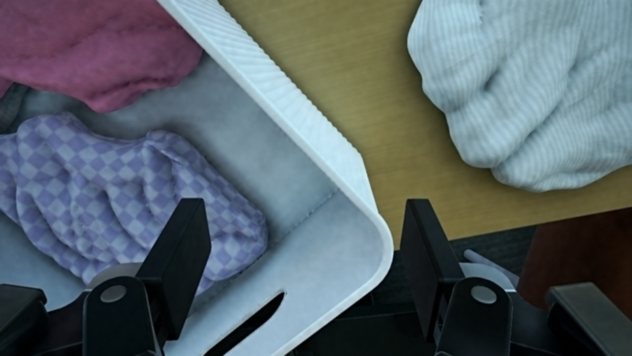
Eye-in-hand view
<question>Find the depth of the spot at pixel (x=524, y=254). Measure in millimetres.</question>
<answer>1165 mm.</answer>
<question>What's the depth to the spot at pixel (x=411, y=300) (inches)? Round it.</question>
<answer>49 in.</answer>
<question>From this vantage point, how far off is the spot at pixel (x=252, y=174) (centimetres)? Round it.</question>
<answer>34 cm.</answer>
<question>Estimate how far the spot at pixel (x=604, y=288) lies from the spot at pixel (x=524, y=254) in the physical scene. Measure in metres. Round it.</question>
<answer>0.82 m.</answer>
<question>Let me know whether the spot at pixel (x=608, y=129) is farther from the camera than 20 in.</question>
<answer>No.</answer>
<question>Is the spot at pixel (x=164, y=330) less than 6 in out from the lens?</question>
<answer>Yes.</answer>
